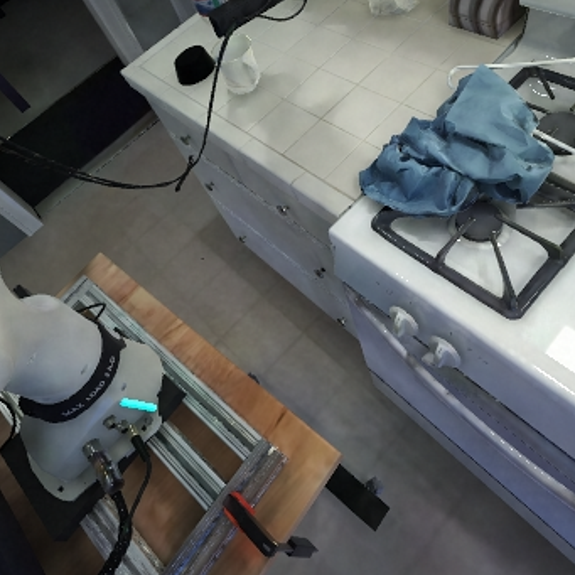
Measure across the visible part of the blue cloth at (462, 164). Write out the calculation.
Actual span ≈ 24.0 cm
Opposite edges: (403, 211), (532, 110)
Span in pixels = √((532 − 403)² + (211 − 110)²) = 164 px
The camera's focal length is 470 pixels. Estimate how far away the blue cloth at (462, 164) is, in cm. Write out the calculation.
Distance from the camera = focal length × actual span / span in pixels = 470 × 24.0 / 164 = 68.8 cm
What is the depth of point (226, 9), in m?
0.738
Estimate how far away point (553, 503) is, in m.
0.845
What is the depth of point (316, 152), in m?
0.894
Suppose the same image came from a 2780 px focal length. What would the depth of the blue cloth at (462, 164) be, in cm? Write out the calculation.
Distance from the camera = focal length × actual span / span in pixels = 2780 × 24.0 / 164 = 406.8 cm
